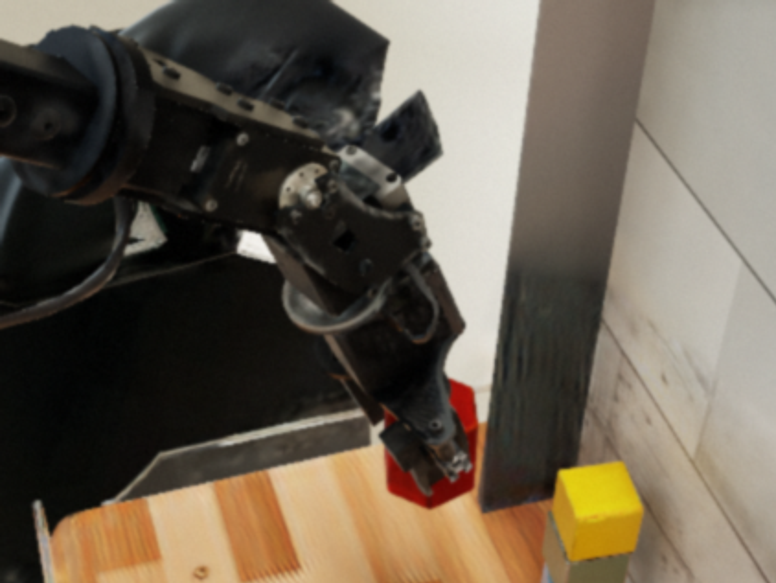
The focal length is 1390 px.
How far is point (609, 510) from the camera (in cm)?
57.6
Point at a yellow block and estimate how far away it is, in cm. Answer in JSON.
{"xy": [600, 491], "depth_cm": 58.3}
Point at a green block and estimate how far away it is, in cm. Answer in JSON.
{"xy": [565, 569], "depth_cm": 59.5}
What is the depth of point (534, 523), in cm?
68.2
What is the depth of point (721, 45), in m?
0.469
